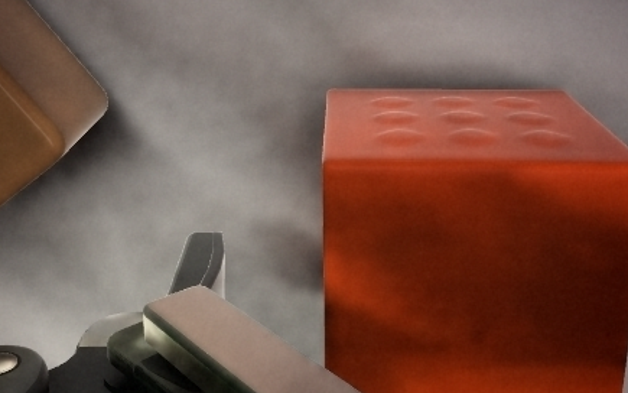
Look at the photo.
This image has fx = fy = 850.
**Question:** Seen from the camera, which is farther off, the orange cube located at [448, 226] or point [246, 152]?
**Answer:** point [246, 152]

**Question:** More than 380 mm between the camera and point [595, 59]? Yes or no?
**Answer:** no

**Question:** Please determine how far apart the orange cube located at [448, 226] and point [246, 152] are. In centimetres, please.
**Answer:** 6.8

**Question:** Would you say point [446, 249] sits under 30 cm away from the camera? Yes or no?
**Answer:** yes

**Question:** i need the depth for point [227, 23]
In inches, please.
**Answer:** 7.4

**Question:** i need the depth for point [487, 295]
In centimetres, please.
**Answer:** 14.8

